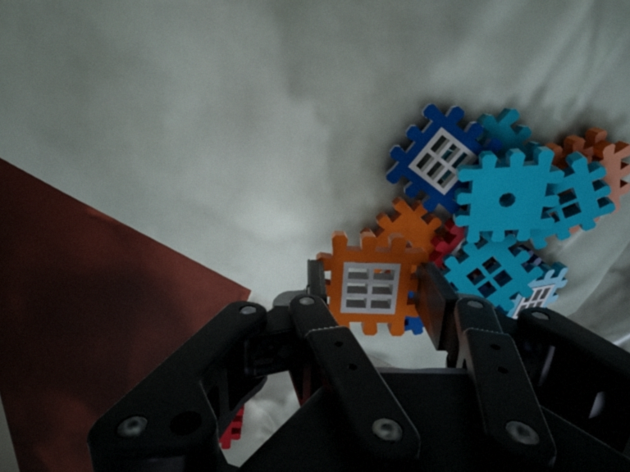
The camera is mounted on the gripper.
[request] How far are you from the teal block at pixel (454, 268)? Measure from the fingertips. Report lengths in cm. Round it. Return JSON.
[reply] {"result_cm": 7}
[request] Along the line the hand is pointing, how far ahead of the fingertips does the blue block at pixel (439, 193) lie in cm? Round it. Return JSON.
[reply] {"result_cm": 4}
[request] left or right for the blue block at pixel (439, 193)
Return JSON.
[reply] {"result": "right"}
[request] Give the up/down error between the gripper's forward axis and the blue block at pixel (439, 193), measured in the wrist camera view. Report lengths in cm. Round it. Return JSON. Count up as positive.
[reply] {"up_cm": 3}
